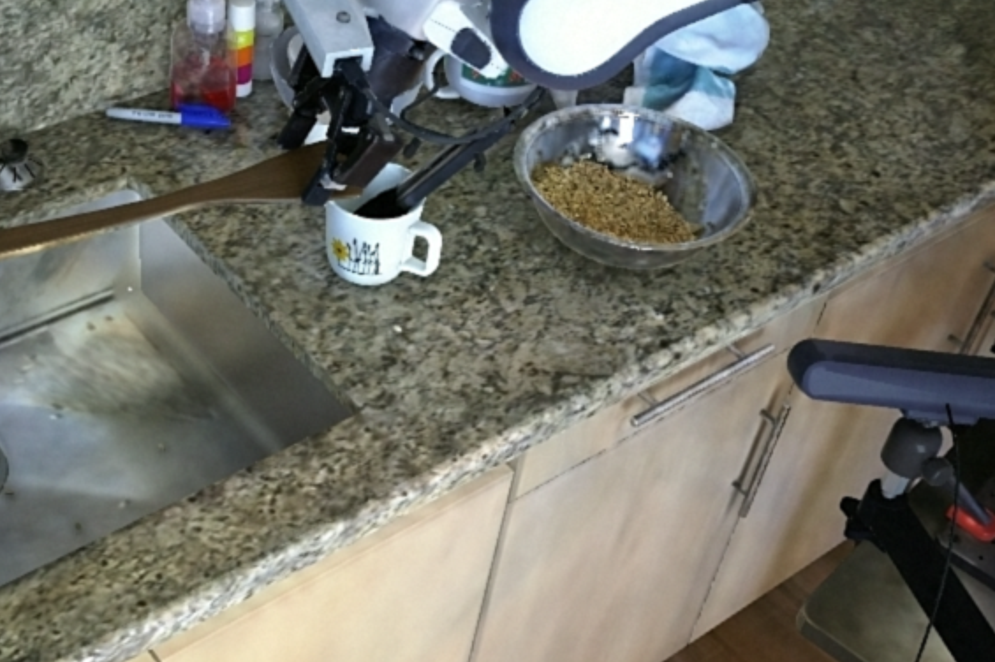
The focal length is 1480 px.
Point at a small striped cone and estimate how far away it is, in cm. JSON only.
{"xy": [29, 169], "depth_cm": 150.2}
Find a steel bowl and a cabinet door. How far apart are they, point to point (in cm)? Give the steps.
Steel bowl: pixel (624, 138), depth ~ 157.2 cm
Cabinet door: pixel (555, 650), depth ~ 173.9 cm
Gap across the image ~ 58.5 cm
Depth gap = 173.9 - 157.2 = 16.7 cm
Distance = sqrt(gap across the image**2 + depth gap**2) = sqrt(58.5**2 + 16.7**2) = 60.8 cm
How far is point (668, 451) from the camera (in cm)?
159.3
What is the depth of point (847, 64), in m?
1.800
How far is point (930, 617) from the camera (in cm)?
86.4
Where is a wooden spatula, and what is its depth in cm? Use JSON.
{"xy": [268, 187], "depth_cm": 119.1}
